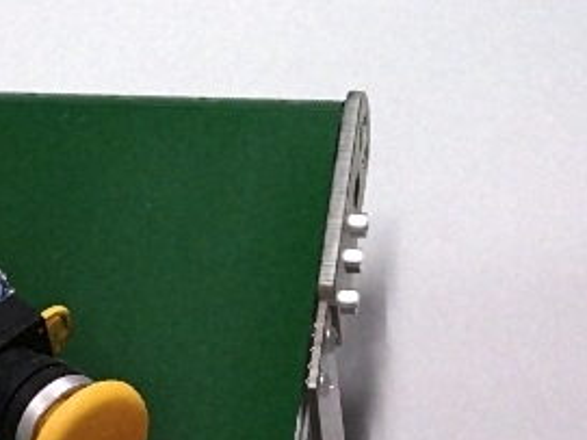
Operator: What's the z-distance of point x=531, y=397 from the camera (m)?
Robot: About 1.58 m.
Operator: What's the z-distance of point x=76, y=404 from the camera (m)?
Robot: About 1.45 m.
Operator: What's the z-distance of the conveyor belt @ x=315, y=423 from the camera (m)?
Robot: About 1.52 m.
